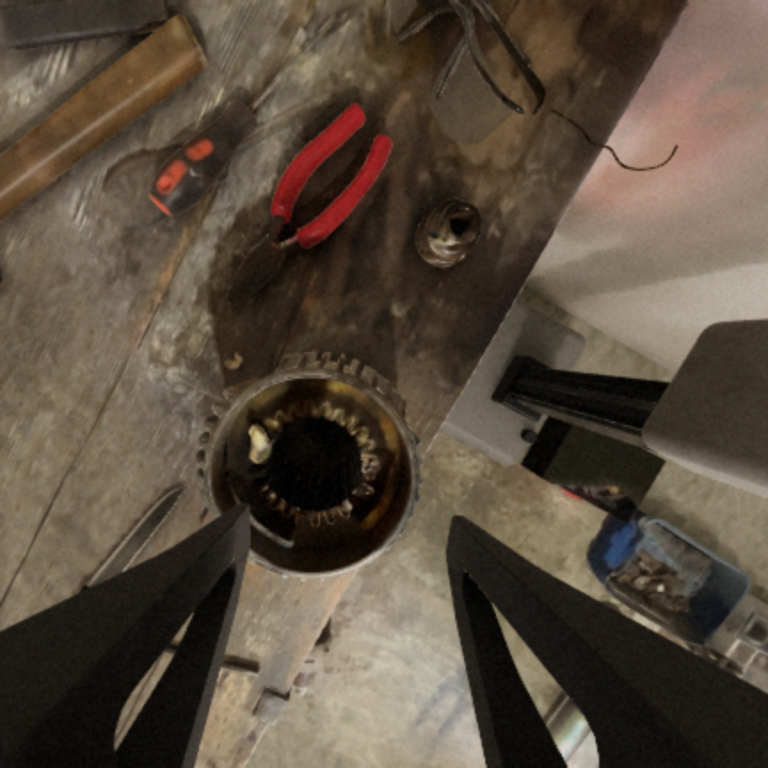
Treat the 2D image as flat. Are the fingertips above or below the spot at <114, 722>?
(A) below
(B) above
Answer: (B)
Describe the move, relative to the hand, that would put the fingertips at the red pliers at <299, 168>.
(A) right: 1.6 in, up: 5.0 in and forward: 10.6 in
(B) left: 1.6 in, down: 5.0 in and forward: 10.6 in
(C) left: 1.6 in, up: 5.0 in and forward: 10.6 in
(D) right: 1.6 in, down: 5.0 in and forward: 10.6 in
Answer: (C)
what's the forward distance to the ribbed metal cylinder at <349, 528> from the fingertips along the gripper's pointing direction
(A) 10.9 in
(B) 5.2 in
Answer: (B)
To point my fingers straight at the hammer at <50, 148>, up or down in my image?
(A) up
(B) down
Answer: (A)
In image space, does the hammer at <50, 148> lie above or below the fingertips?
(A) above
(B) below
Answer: (A)
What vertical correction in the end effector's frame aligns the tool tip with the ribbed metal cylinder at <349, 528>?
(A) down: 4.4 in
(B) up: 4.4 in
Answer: (A)
